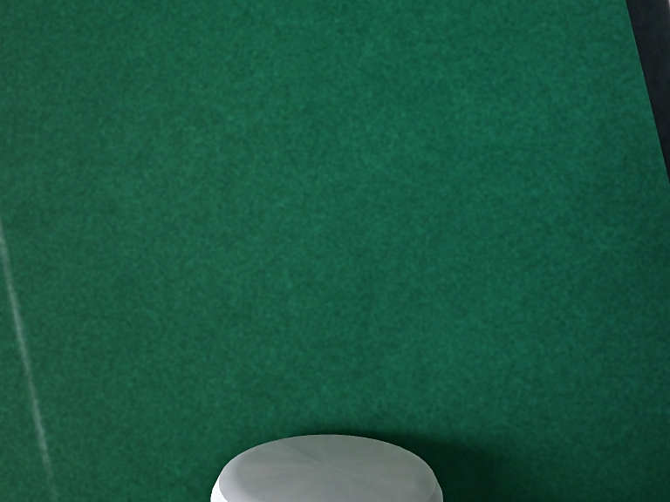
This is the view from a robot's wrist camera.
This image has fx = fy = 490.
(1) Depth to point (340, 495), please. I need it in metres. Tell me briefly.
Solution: Around 0.068 metres.
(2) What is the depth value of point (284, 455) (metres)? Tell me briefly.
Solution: The camera is 0.082 metres from point (284, 455).
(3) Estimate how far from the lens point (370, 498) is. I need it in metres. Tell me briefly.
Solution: The camera is 0.067 metres from point (370, 498).
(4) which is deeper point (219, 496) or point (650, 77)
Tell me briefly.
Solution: It's point (650, 77).
